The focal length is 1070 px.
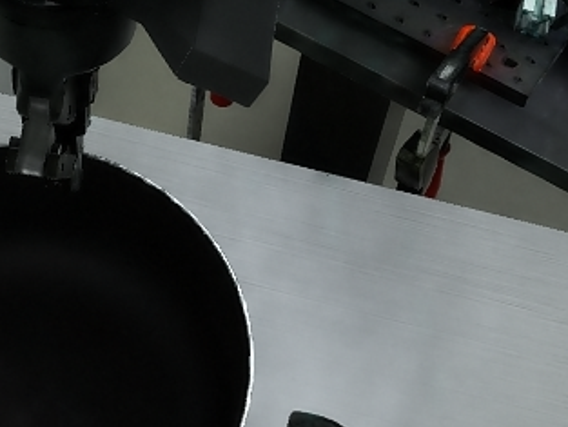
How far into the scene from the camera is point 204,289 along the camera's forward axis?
604 millimetres

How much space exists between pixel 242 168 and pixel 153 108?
128.8 centimetres

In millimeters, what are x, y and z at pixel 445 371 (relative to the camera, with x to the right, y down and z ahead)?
(103, 101, 689)

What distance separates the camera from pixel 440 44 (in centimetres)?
82.3

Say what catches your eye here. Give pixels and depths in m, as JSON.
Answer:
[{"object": "black pot", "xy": [44, 406], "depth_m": 0.608}]

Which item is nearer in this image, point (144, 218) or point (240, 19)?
point (240, 19)

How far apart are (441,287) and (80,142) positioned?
28.7 cm

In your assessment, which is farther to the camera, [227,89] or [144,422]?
[144,422]

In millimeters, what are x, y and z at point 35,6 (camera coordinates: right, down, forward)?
(-103, -86, 438)

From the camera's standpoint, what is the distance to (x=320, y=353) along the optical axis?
68.3cm

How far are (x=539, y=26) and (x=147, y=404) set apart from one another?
0.438m

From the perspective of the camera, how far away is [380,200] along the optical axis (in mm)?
768

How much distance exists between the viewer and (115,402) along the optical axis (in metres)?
0.616

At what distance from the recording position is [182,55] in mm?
430

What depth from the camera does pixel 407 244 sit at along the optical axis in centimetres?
74.8

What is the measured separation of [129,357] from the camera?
2.073 ft

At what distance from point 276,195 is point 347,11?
17.7cm

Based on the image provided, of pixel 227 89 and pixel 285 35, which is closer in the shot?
pixel 227 89
